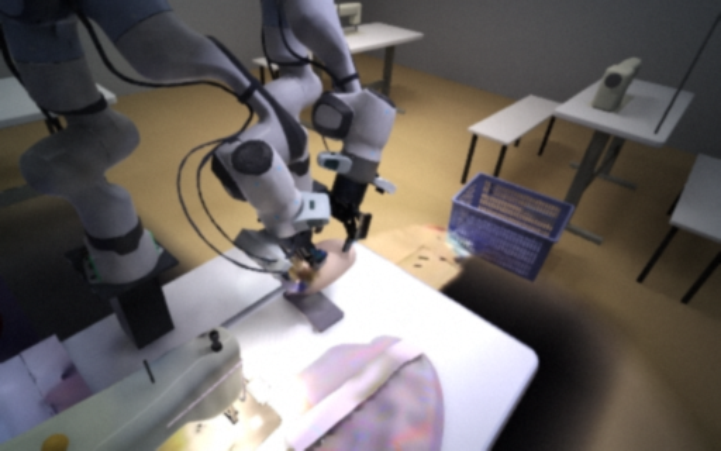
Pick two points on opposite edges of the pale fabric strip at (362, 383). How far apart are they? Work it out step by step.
Real span: about 33.1 cm
Edges: (290, 443), (418, 339)
Span in pixels = sqrt((418 - 290)^2 + (443 - 339)^2) = 165 px
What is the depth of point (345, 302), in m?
1.005
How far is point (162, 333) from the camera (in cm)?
122.1
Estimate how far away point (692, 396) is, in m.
1.706
